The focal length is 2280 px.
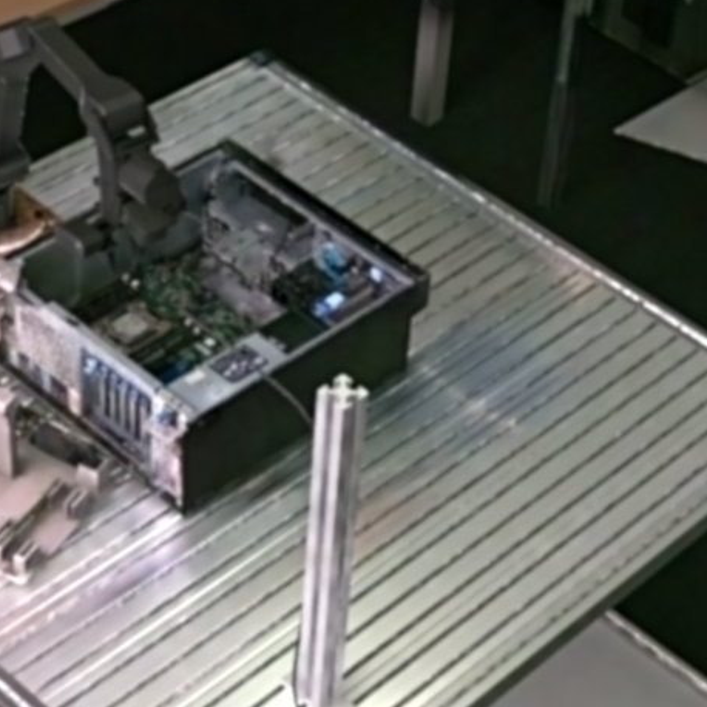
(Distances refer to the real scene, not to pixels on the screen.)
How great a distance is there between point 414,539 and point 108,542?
40.2 cm

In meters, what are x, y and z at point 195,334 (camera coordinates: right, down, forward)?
(-0.225, -0.028, 3.277)

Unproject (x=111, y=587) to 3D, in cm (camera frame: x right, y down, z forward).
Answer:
(-30.8, 29.9, 296.4)

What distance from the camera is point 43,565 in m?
2.985

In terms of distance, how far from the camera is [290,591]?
9.760 feet

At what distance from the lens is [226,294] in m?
3.380

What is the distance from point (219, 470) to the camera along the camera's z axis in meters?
3.060

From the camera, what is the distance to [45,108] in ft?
16.756

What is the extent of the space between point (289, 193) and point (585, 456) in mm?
575

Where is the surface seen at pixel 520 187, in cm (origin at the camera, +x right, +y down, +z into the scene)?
(36.8, -36.5, 500.3)

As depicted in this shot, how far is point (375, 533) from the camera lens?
3.060 meters

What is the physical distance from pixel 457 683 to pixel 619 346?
2.306 ft

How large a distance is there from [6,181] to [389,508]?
2.540ft

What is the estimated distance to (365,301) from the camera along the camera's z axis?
10.428ft

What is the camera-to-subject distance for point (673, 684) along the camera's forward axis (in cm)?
378.1

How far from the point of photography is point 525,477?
3171 mm

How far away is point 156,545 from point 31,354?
1.146ft
